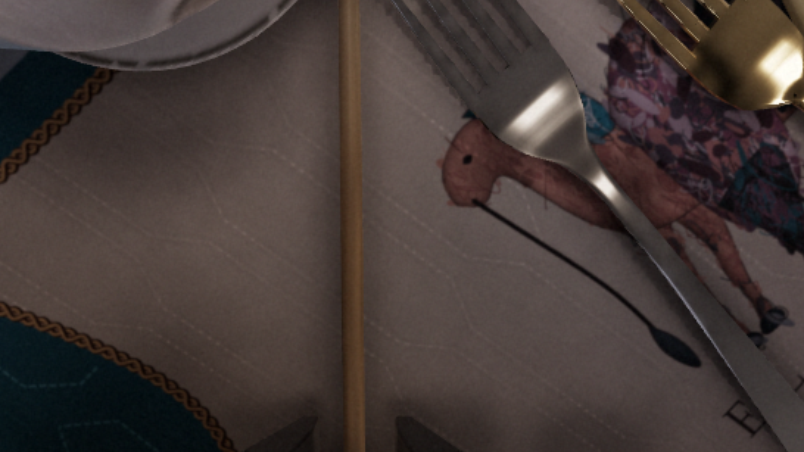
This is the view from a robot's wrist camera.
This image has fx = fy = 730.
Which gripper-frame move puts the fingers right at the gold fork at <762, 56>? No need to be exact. 11cm to the right, 9cm up, 4cm forward
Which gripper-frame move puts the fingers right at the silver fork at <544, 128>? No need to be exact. 5cm to the right, 7cm up, 4cm forward
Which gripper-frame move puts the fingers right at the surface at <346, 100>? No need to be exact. 0cm to the left, 8cm up, 4cm forward
